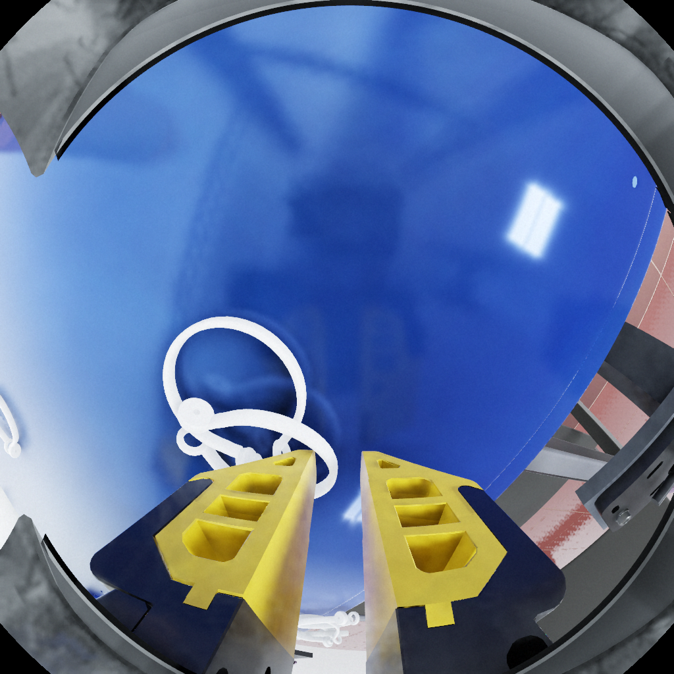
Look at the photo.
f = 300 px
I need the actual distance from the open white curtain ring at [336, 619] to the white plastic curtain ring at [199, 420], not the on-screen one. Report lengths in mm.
199 millimeters

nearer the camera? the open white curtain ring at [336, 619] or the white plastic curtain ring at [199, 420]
The white plastic curtain ring

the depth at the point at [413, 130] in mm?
63 millimeters

